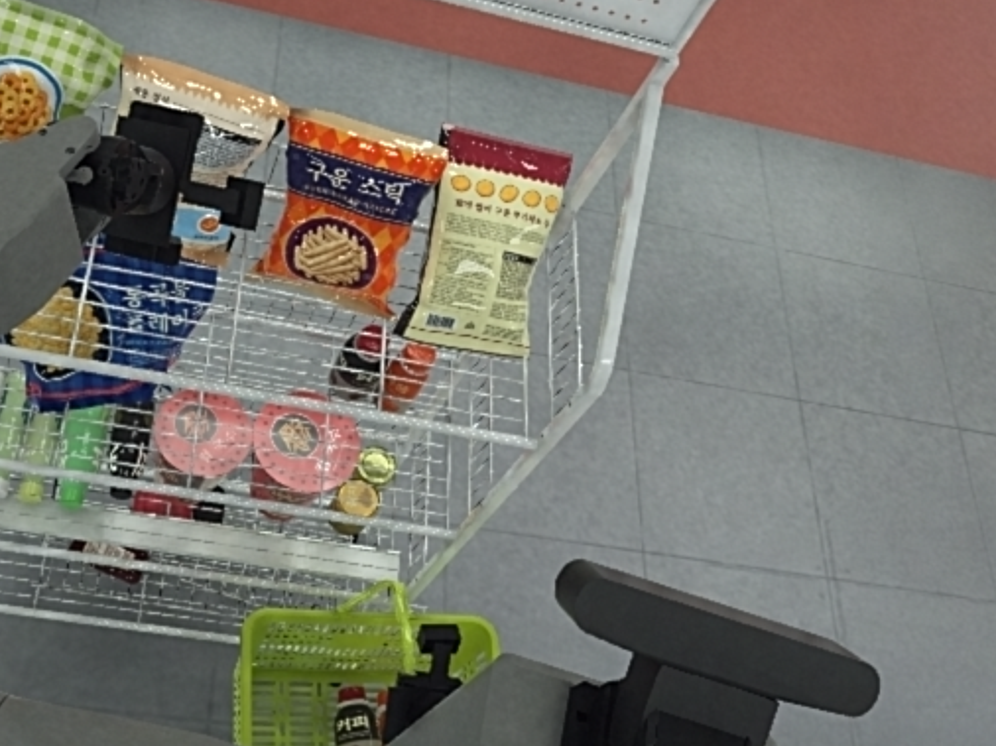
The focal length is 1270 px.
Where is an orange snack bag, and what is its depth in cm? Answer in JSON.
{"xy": [371, 203], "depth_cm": 130.0}
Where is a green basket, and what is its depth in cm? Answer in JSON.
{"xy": [477, 626], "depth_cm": 169.2}
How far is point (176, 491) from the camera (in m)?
1.50
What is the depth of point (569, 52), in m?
3.01
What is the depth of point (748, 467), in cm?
255.0
